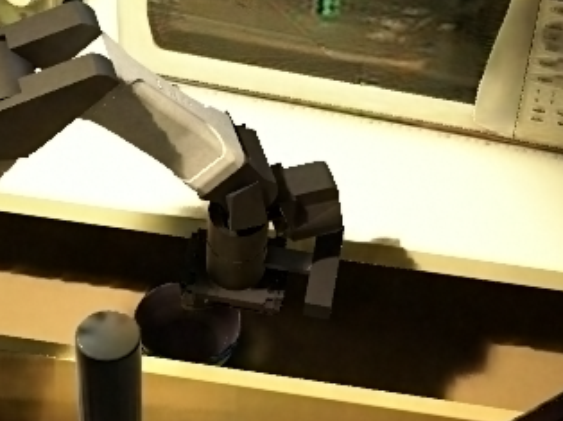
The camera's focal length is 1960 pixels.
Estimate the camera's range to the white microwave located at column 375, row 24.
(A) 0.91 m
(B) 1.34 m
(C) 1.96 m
(C)
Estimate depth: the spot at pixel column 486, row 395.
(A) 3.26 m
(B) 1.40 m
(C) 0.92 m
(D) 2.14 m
(D)
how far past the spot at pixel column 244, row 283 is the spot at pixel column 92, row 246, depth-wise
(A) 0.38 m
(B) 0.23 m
(A)
